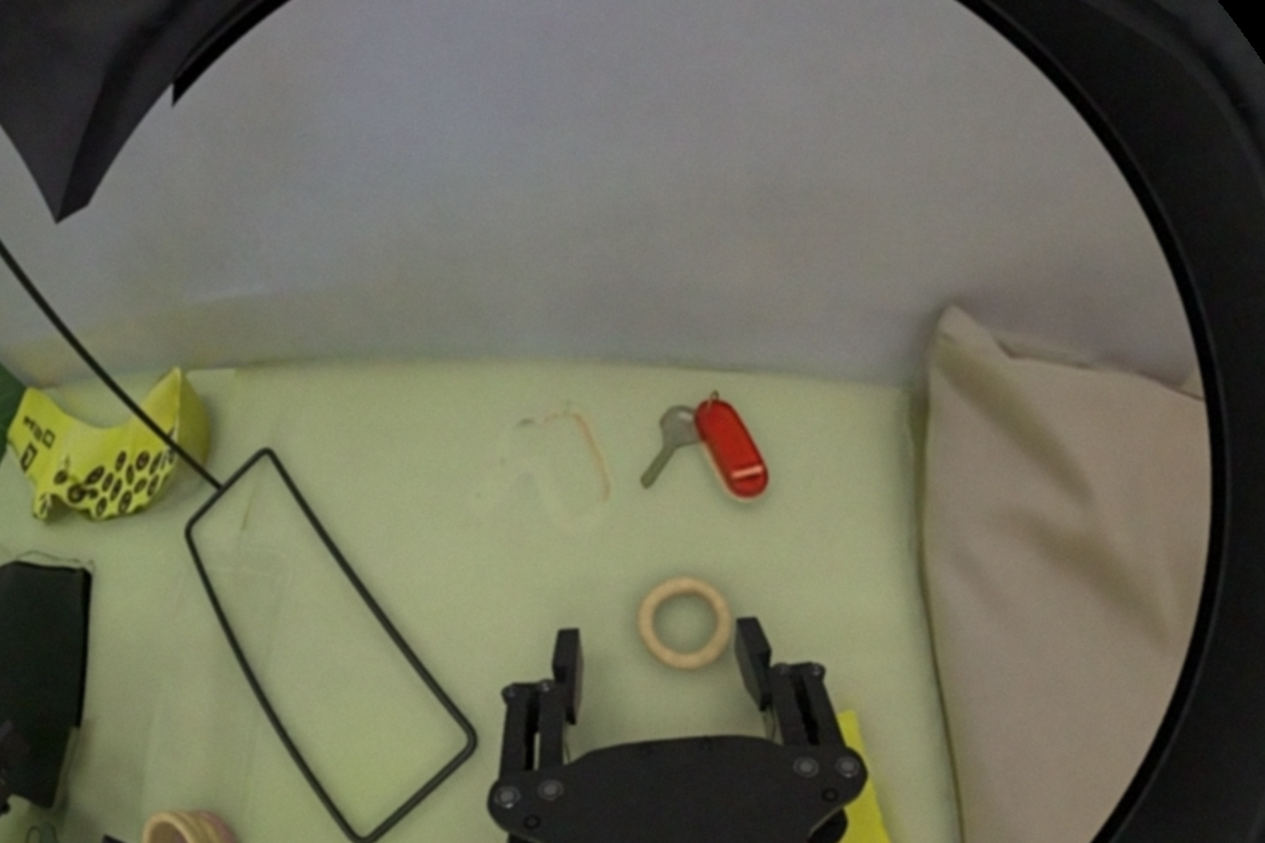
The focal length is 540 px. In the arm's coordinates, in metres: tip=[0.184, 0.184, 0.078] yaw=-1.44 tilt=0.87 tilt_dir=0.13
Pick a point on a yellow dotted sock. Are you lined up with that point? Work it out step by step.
Yellow dotted sock: at (134, 457)
Where the gripper would land if it went straight down: (654, 662)
Offset right in the image ≈ -0.325 m
Offset up in the image ≈ 0.112 m
Image right, in the arm's axes = (cos(yaw), sin(yaw)) = (cos(-1.44), sin(-1.44)) = (0.130, -0.991)
Image up, in the arm's axes = (-sin(yaw), cos(yaw)) = (0.991, 0.130)
Move = offset right * image right + offset up * image up = -0.325 * (0.130, -0.991) + 0.112 * (0.991, 0.130) = (0.069, 0.337) m
Goal = tip + move = (0.184, 0.184) + (0.069, 0.337) = (0.253, 0.521) m
Length of the move = sqrt(0.069^2 + 0.337^2) = 0.344 m
Lined up (within 0.02 m)? 0.344 >= 0.02, so no
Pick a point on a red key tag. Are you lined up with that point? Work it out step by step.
Red key tag: at (747, 465)
Where the gripper would land if it went straight down: (654, 662)
Offset right in the image ≈ 0.048 m
Offset up in the image ≈ 0.087 m
Image right, in the arm's axes = (cos(yaw), sin(yaw)) = (cos(-1.44), sin(-1.44)) = (0.130, -0.991)
Image up, in the arm's axes = (-sin(yaw), cos(yaw)) = (0.991, 0.130)
Move = offset right * image right + offset up * image up = 0.048 * (0.130, -0.991) + 0.087 * (0.991, 0.130) = (0.092, -0.036) m
Goal = tip + move = (0.184, 0.184) + (0.092, -0.036) = (0.276, 0.148) m
Length of the move = sqrt(0.092^2 + (-0.036)^2) = 0.099 m
Lined up (within 0.02 m)? 0.099 >= 0.02, so no
